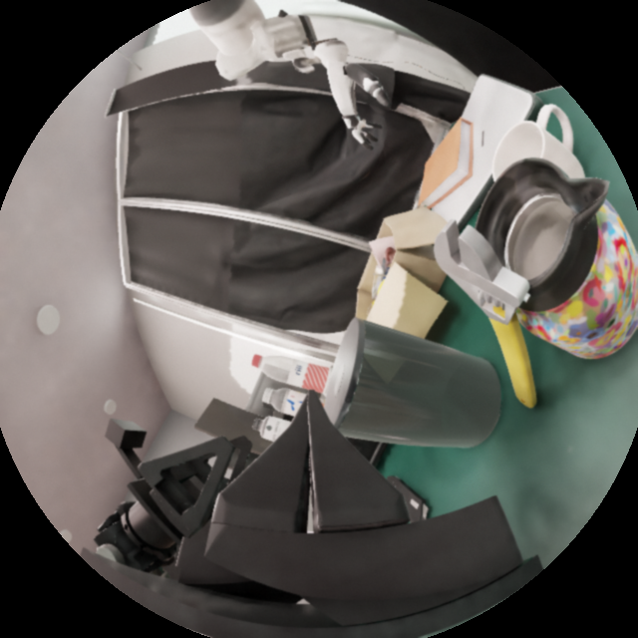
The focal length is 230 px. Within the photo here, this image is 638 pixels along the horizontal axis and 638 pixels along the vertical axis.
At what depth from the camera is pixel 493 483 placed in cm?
14.9

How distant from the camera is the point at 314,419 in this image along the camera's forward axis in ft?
0.254

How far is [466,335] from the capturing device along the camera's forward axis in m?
0.302

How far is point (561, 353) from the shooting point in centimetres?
12.8

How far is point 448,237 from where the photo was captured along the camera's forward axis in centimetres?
9.1

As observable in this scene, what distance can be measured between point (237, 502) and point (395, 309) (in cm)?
39.4

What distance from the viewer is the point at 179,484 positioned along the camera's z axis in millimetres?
126

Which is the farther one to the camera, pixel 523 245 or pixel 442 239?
pixel 523 245

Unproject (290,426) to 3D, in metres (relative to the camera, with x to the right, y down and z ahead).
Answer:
(-0.010, 0.038, 0.076)

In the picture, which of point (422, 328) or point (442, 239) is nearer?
point (442, 239)

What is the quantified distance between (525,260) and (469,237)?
13.1 centimetres

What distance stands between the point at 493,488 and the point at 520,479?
3.7 cm

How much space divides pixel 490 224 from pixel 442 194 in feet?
1.363

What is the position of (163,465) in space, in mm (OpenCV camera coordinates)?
(-116, 110, 122)

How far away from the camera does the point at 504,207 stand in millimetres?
113

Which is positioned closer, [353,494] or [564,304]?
[353,494]

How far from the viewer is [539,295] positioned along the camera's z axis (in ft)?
0.258
